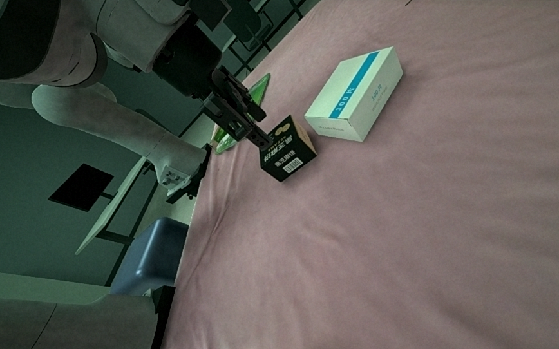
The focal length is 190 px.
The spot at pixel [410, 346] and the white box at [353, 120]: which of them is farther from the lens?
the white box at [353, 120]
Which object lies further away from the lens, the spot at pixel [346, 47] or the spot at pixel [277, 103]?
the spot at pixel [277, 103]
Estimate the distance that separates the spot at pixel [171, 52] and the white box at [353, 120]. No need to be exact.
0.22 meters
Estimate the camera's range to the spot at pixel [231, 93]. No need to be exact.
0.25 meters
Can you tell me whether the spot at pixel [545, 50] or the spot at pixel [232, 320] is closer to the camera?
the spot at pixel [545, 50]
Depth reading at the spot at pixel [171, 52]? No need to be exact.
0.20 meters
